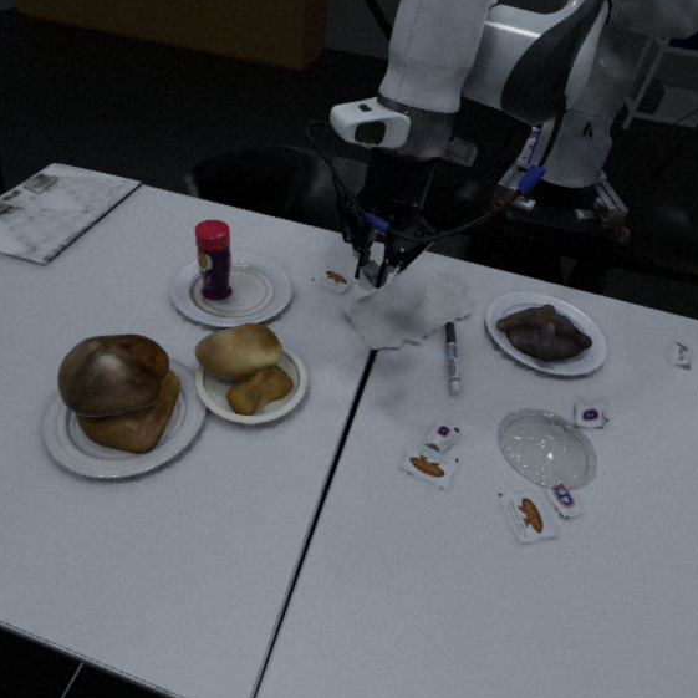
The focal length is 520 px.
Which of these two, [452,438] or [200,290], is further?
[200,290]

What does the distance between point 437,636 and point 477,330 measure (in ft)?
1.50

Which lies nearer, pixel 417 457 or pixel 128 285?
pixel 417 457

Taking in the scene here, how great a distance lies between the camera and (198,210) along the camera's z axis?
983mm

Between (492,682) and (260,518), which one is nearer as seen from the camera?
(492,682)

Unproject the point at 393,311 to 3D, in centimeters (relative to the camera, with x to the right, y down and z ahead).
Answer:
(7.0, -6.2, 83.7)

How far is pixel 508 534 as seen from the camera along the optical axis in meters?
0.60

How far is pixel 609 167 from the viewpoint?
1313 mm

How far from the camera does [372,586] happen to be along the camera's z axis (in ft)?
1.76

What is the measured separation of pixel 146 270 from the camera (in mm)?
841

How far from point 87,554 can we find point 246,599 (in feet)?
0.55

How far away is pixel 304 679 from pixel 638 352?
68.5 cm

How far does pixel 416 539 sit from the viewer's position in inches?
22.78

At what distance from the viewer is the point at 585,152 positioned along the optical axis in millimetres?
1027

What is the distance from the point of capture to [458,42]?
48.0 centimetres

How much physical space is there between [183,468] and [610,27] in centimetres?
100.9

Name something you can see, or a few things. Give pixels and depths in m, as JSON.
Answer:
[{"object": "white napkin", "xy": [426, 300], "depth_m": 0.867}, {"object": "clear round glassware", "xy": [546, 448], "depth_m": 0.648}, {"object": "dark brown bread", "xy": [533, 326], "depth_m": 0.799}]

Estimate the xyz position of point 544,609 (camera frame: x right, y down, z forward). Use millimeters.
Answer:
(196, 262, 545)
